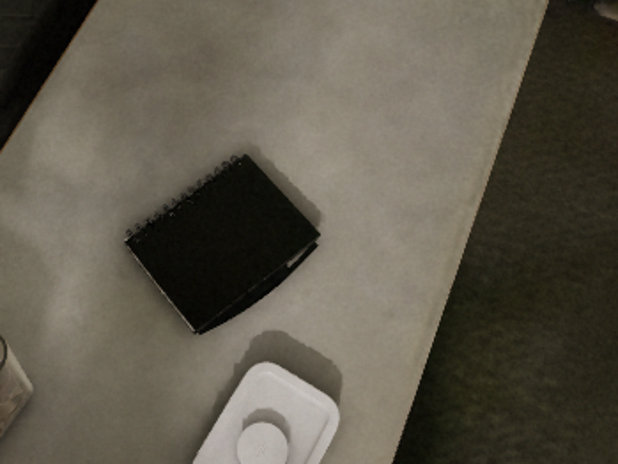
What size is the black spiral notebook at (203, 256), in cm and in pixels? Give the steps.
Real size ≈ 18.0 cm
Edge pixels: (159, 290), (284, 196)
Apparent size = sqrt((284 - 159)^2 + (290 - 196)^2) = 156 px
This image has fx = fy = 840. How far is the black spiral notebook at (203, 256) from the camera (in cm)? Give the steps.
Depth = focal length * real size / apparent size = 840 * 18.0 / 156 = 96.9 cm
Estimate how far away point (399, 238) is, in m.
0.967
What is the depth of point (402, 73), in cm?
107.1
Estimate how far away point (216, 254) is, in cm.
93.8
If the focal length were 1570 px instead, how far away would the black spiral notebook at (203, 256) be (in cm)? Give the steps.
Depth = focal length * real size / apparent size = 1570 * 18.0 / 156 = 181.2 cm
